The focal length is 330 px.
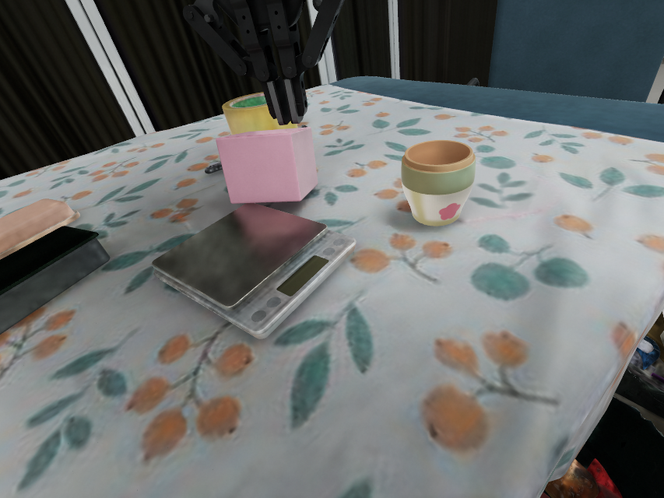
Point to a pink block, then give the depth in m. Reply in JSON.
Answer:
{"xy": [264, 166], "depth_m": 0.297}

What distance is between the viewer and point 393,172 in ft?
1.181

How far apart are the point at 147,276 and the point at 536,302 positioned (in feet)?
0.932

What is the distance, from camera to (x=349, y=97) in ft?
2.144

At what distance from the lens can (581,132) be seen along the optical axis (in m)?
0.369

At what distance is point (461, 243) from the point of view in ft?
0.805

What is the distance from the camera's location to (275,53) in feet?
2.959

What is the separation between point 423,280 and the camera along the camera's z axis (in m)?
0.221

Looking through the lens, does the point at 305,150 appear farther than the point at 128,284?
Yes

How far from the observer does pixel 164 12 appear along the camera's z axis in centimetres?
80.4

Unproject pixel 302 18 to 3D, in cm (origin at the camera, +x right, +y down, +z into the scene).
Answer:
(-7.3, -60.5, 87.4)

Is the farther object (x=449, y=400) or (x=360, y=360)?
(x=360, y=360)

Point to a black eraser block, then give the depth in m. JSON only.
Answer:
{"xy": [39, 278], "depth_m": 0.262}

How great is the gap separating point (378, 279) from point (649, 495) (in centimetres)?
64.9

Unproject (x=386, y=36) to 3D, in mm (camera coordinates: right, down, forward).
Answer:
(205, -781, 1200)

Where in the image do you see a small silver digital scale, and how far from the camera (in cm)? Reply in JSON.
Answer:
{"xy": [254, 282], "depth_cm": 22.3}

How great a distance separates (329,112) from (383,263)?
0.430 meters

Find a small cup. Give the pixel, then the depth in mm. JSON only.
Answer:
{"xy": [433, 175], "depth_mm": 233}

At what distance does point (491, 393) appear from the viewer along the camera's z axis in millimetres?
154

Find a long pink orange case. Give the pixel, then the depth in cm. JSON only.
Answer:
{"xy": [26, 222], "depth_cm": 35.1}

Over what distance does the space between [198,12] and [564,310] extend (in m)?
0.331

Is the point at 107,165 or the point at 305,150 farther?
the point at 107,165
